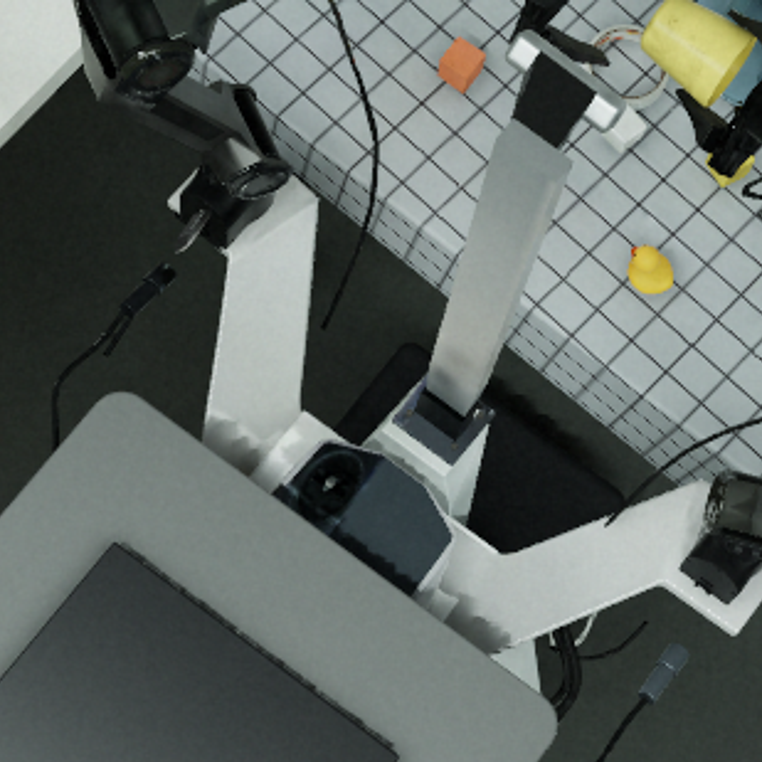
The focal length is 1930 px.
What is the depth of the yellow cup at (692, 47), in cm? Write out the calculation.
Actual size ~ 6.7 cm
Endpoints: (672, 78), (716, 12)
Size in pixels = sqrt((716 - 672)**2 + (78 - 12)**2) = 79 px
Depth = focal length * actual size / size in pixels = 1930 * 6.7 / 79 = 163.7 cm
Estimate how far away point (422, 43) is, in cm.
201.6
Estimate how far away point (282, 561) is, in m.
1.749
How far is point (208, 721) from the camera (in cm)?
168.6
